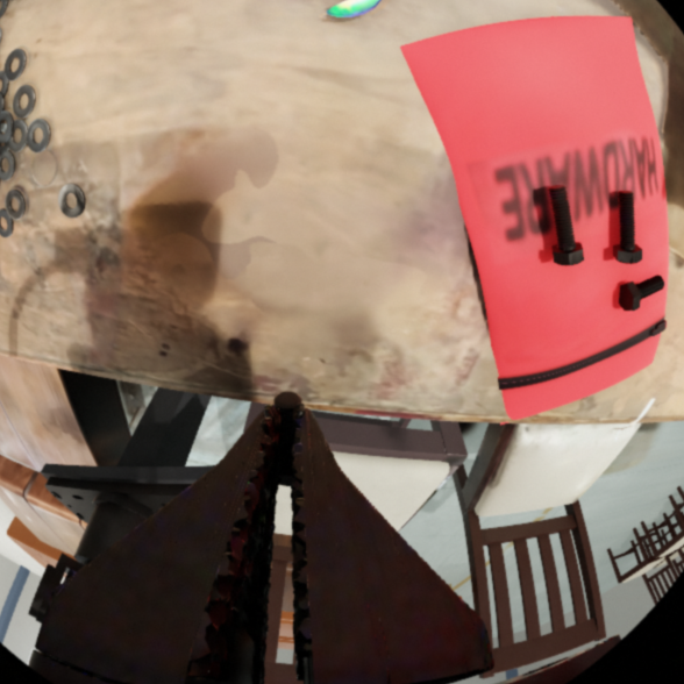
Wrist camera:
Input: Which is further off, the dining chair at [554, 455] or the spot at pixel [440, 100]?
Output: the dining chair at [554, 455]
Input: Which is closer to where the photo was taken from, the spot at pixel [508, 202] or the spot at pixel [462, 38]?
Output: the spot at pixel [462, 38]
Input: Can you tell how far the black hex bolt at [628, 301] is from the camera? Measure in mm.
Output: around 128mm
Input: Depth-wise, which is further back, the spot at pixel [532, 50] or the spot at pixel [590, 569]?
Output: the spot at pixel [590, 569]
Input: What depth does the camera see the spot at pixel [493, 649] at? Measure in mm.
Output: around 561mm
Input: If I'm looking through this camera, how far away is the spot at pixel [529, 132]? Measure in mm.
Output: around 101mm
